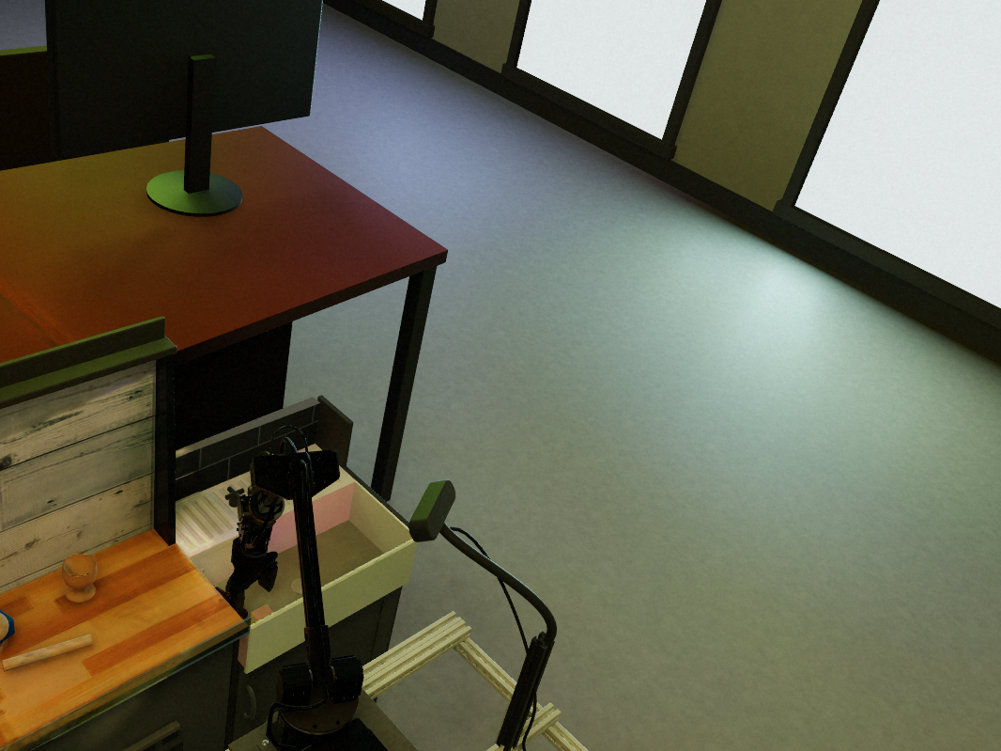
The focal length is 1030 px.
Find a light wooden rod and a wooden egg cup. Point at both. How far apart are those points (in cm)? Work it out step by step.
Light wooden rod: at (27, 658), depth ≈ 138.0 cm
Wooden egg cup: at (85, 571), depth ≈ 148.4 cm
Gap across the image ≈ 10.6 cm
Depth gap = 148.4 − 138.0 = 10.4 cm
Distance = √(gap across the image² + depth gap²) = √(10.6² + 10.4²) = 14.8 cm
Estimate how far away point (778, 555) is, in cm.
264.5
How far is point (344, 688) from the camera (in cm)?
121.2
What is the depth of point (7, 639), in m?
1.405
